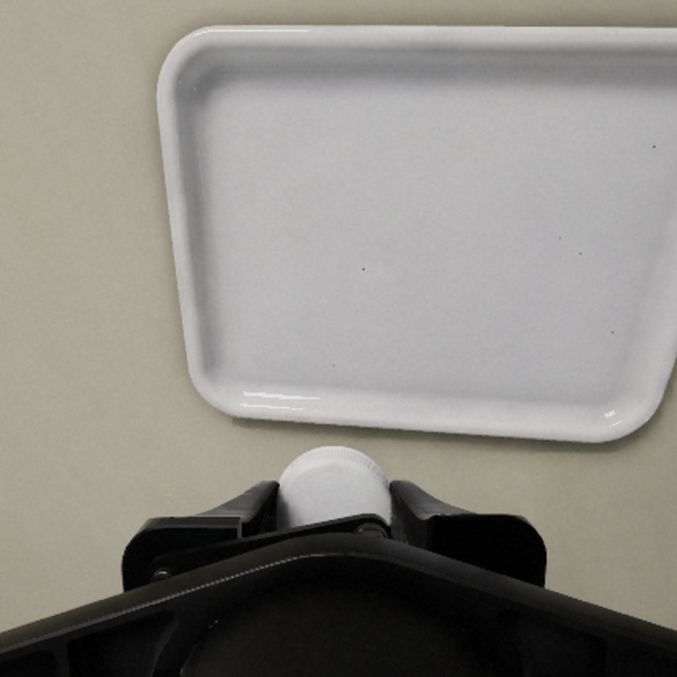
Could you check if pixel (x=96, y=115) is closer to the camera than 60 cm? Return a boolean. True
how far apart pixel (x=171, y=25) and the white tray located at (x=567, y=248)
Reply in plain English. approx 21.4 cm
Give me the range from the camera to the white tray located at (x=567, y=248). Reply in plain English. That's 26.8 cm.
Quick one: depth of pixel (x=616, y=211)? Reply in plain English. That's 25.9 cm.
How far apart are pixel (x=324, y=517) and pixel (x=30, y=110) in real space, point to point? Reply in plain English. I'd say 25.1 cm.
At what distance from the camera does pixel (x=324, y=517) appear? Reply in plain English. Around 16.5 cm.
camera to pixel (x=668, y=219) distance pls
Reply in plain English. 25.9 cm or so.
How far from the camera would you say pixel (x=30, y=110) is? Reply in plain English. About 27.4 cm.
